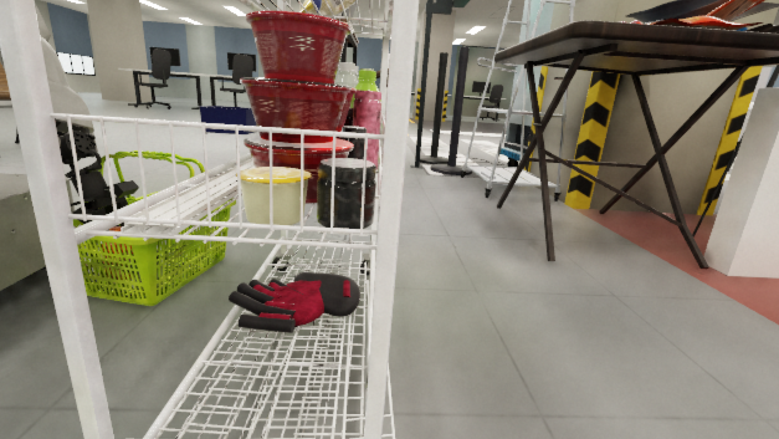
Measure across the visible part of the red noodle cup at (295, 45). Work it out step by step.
True size ~ 9.4 cm
Opposite edges: (256, 42), (342, 50)
Size in pixels = sqrt((342 - 256)**2 + (50 - 42)**2) = 86 px
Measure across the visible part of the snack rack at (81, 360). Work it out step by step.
True size ~ 26.5 cm
Opposite edges: (33, 205), (400, 205)
Size in pixels = 400 - 33 = 367 px
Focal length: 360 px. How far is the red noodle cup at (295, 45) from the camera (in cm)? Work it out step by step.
Distance from the camera = focal length * true size / size in pixels = 360 * 9.4 / 86 = 39.3 cm
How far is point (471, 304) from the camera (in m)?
0.94
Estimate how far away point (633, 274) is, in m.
1.17
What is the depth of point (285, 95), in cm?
37.1
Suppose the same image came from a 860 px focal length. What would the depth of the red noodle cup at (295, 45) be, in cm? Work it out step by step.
Distance from the camera = focal length * true size / size in pixels = 860 * 9.4 / 86 = 94.0 cm
